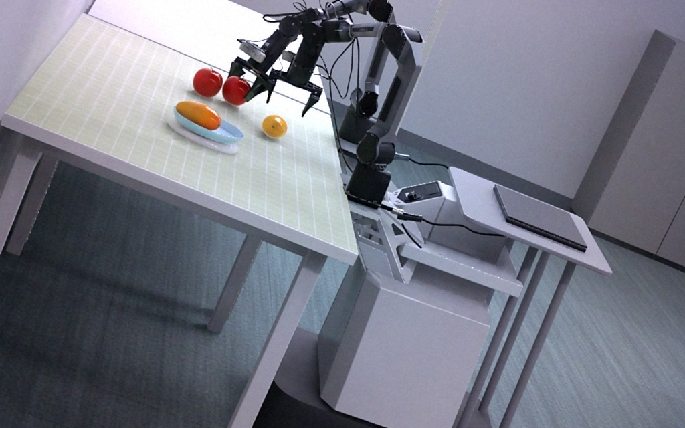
- range to the red apple at (231, 86): 4.22m
- point-to-point distance the blue plate at (230, 137)–the white plate at (181, 128): 0.12m
- the white plate at (181, 128) depth estimate: 3.69m
